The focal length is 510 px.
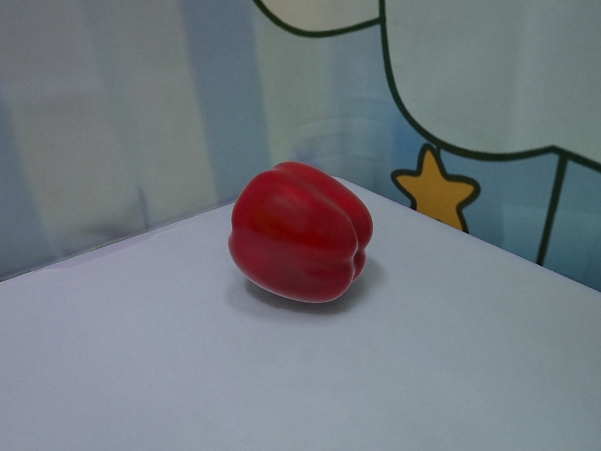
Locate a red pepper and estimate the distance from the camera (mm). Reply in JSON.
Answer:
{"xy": [325, 239], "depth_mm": 282}

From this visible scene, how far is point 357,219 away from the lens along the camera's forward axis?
0.30m

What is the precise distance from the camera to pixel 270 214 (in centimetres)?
28.6

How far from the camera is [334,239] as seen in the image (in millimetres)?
283

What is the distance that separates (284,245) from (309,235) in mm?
15

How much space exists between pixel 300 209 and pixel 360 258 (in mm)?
53

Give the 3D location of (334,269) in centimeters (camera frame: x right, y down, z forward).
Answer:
(2.0, 2.5, 29.1)

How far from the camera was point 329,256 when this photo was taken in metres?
0.28

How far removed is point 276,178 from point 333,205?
37mm

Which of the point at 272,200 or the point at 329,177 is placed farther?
the point at 329,177

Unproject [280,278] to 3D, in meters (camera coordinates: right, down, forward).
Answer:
(-0.012, 0.031, 0.294)

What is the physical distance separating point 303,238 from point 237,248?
0.04 meters

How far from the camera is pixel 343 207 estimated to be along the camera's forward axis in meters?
0.30

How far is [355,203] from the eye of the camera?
30.3 cm

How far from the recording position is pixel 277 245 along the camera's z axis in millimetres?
286

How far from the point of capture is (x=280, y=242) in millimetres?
285

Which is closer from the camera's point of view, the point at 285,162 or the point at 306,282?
the point at 306,282
